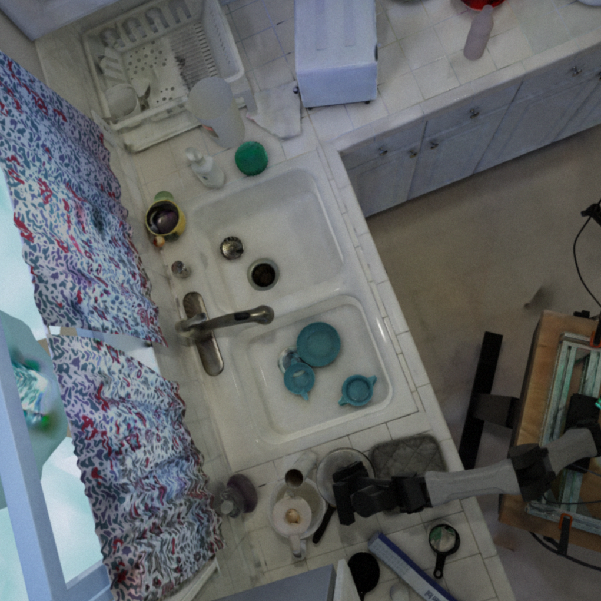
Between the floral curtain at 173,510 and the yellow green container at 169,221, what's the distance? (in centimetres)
about 92 cm

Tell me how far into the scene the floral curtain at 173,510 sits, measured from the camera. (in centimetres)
about 93 cm

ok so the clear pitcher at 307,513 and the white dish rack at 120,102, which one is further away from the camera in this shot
the white dish rack

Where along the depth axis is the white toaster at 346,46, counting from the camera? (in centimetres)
about 141 cm

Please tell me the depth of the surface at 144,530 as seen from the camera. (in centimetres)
about 81 cm

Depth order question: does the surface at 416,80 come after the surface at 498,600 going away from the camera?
yep

